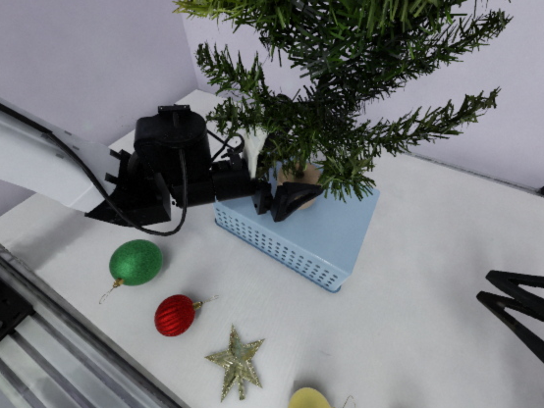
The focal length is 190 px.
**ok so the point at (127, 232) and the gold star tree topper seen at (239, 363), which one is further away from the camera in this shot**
the point at (127, 232)

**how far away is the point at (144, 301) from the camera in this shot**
324 millimetres

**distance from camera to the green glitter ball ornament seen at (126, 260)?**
290 millimetres

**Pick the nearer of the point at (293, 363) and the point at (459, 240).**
the point at (293, 363)

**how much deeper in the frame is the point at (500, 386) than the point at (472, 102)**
167 millimetres

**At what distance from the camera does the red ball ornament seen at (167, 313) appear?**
269 millimetres

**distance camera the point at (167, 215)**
238 millimetres

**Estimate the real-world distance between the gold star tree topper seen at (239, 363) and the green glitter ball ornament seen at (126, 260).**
233 millimetres

